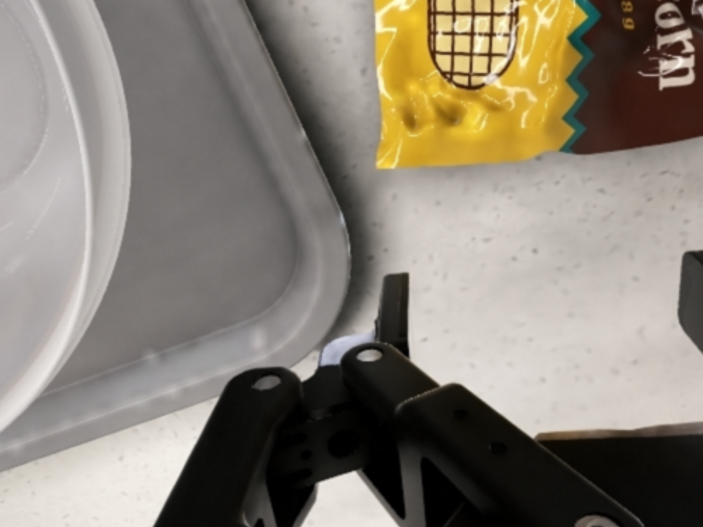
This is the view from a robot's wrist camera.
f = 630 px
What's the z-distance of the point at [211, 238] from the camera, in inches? 9.7 in
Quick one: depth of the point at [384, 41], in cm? 19.9 cm
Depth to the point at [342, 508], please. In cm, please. 30.3 cm
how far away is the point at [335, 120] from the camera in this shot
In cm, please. 22.6 cm
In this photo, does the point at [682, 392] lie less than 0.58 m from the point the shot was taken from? yes
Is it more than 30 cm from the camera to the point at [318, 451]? no
